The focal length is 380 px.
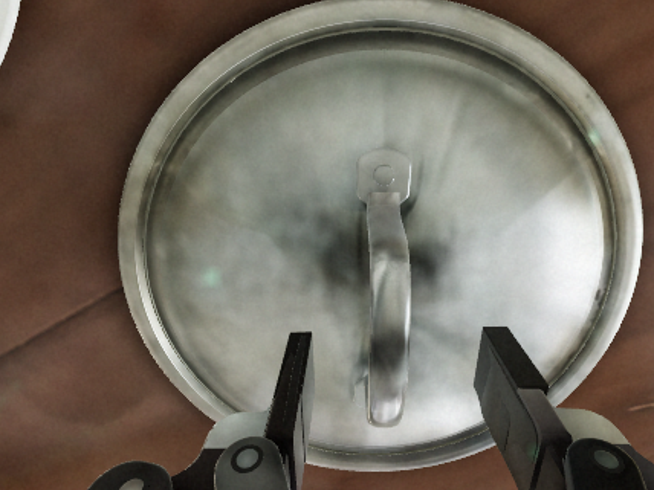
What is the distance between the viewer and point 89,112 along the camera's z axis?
5.26 inches

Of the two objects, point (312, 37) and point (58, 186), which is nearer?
point (312, 37)

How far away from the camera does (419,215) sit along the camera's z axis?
12.6 centimetres

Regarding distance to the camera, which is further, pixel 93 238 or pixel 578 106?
pixel 93 238

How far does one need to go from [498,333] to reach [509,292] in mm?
37

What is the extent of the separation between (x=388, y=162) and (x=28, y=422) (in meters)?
0.206

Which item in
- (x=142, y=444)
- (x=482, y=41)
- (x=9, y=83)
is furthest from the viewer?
(x=142, y=444)

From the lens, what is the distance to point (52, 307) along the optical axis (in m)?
0.164

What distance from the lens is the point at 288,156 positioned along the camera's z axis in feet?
0.411

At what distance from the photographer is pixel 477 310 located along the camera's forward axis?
0.139 m

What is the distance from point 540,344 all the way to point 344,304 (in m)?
0.081

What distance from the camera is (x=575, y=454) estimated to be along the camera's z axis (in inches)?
2.70

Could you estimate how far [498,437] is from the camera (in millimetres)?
97

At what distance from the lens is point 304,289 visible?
139 mm

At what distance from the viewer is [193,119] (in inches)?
5.02

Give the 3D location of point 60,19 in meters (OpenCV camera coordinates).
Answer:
(-0.081, -0.070, 0.124)

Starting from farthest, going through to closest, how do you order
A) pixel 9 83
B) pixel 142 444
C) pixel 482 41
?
pixel 142 444 → pixel 9 83 → pixel 482 41

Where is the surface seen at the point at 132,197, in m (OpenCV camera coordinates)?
(-0.065, -0.016, 0.135)

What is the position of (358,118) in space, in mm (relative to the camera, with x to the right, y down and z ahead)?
(10, -40, 120)

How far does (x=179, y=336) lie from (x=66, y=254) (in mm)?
53

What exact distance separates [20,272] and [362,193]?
0.139 meters

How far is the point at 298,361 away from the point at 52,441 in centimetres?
17.0

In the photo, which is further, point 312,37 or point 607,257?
point 607,257
